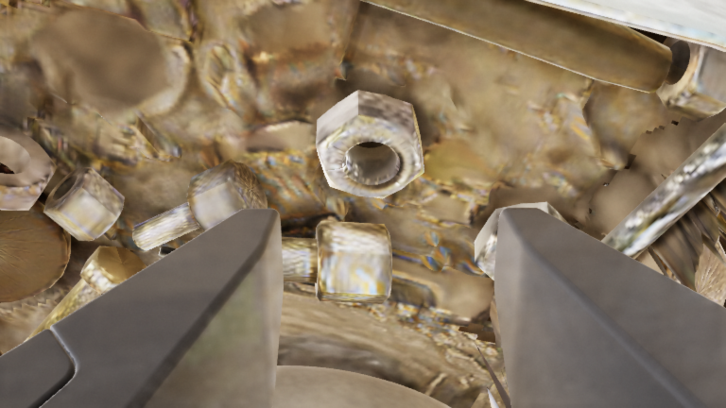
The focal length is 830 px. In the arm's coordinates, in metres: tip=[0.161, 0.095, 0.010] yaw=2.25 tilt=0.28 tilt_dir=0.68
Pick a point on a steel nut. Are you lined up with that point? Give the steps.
Steel nut: at (333, 149)
Spot straight below the gripper: (384, 124)
Error right in the image ≈ -0.007 m
Error up in the image ≈ -0.004 m
Image right, in the arm's axes = (cos(yaw), sin(yaw)) = (cos(2.25), sin(2.25)) = (-0.628, 0.778)
Image up, in the arm's axes = (-sin(yaw), cos(yaw)) = (-0.778, -0.628)
Move = error right · image right + error up · image up = -0.007 · (-0.628, 0.778) + (-0.004) · (-0.778, -0.628) = (0.008, -0.003) m
New position = tip + move = (0.161, 0.095) + (0.008, -0.003) = (0.169, 0.092) m
Length of the move = √(0.008² + (-0.003)²) = 0.009 m
Lined up (within 0.02 m)? 0.009 < 0.02, so yes
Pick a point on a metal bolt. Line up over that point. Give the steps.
Metal bolt: at (207, 200)
Spot straight below the gripper: (384, 124)
Error right in the image ≈ -0.026 m
Error up in the image ≈ -0.015 m
Image right, in the arm's axes = (cos(yaw), sin(yaw)) = (cos(2.25), sin(2.25)) = (-0.628, 0.778)
Image up, in the arm's axes = (-sin(yaw), cos(yaw)) = (-0.778, -0.628)
Move = error right · image right + error up · image up = -0.026 · (-0.628, 0.778) + (-0.015) · (-0.778, -0.628) = (0.028, -0.011) m
New position = tip + move = (0.161, 0.095) + (0.028, -0.011) = (0.189, 0.084) m
Length of the move = √(0.028² + (-0.011)²) = 0.030 m
Lined up to begin with (within 0.02 m)? 0.030 ≥ 0.02, so no
